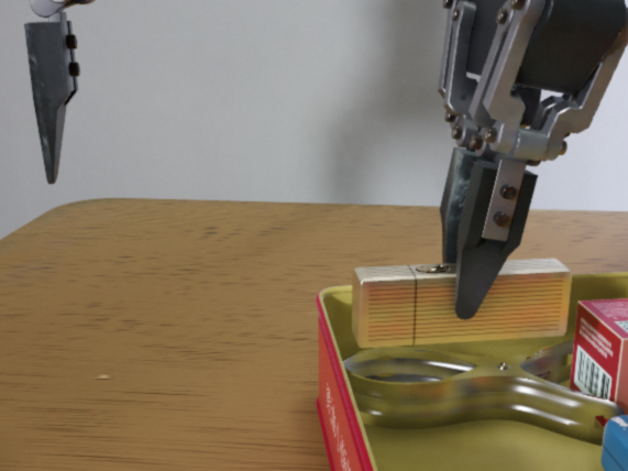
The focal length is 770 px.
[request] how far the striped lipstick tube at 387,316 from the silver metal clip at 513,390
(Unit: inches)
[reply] Close to 3.4 inches.
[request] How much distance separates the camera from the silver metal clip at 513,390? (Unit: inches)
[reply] 13.3 inches or so.
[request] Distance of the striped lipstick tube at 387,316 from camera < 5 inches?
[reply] no
